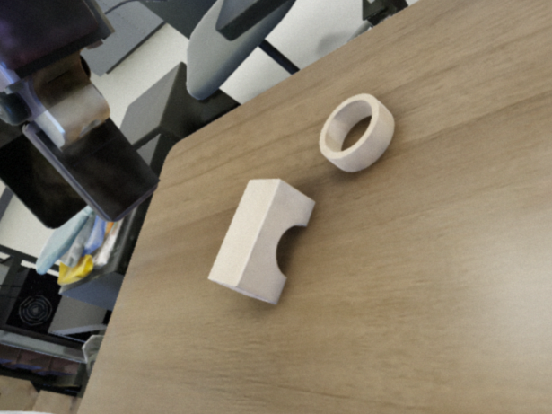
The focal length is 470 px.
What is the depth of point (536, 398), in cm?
14.8
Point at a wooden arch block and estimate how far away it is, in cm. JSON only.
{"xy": [244, 256], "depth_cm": 24.1}
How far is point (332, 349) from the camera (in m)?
0.213
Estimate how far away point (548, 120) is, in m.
0.189
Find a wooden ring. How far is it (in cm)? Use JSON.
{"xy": [359, 158], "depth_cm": 24.5}
